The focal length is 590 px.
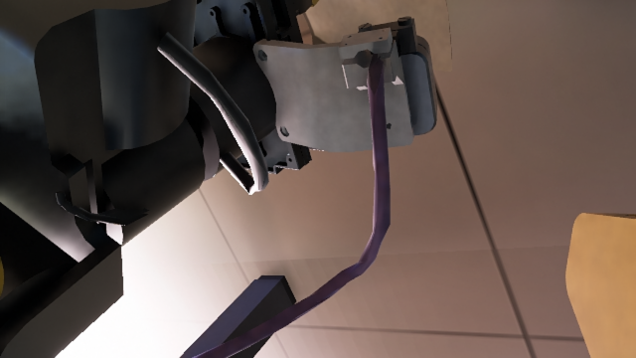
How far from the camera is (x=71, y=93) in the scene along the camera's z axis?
6.99 inches

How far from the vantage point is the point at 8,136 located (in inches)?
7.64

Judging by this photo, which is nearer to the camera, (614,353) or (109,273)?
(614,353)

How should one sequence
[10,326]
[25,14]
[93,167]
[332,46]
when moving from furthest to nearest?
[332,46] > [93,167] > [10,326] > [25,14]

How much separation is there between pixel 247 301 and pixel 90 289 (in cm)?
46.4

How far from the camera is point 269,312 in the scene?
0.661 m

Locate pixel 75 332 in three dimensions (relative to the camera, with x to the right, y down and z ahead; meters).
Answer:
(-0.089, 0.056, 0.217)

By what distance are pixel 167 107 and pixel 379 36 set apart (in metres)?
0.086

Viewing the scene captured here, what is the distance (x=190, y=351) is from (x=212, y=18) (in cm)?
42.2

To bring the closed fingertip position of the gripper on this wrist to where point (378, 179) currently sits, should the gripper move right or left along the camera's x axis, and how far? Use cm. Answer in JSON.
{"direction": "right", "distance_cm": 2.8}

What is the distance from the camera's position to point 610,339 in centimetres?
8.7

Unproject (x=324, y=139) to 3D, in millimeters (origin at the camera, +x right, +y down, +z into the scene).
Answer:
(3, -19, 282)

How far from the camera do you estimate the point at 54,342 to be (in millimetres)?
207

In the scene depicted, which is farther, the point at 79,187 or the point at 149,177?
the point at 149,177

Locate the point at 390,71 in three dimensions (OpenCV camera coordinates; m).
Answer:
(0.028, -0.042, 0.231)

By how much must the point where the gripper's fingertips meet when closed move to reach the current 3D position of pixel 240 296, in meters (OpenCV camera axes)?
(-0.083, 0.125, 0.579)

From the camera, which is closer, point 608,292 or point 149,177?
point 608,292

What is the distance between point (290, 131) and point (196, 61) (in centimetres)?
11.3

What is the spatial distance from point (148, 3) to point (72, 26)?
0.075 feet

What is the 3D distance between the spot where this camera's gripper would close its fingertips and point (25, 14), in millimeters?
108

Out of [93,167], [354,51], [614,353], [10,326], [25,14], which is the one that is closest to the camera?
[614,353]

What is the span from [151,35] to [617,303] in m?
0.147

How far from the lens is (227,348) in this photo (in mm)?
210

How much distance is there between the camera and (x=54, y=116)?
0.177 meters

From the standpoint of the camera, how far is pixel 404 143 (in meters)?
0.274

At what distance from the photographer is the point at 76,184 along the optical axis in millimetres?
192

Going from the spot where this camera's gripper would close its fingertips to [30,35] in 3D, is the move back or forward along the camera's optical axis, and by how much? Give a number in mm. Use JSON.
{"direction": "forward", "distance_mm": 56}
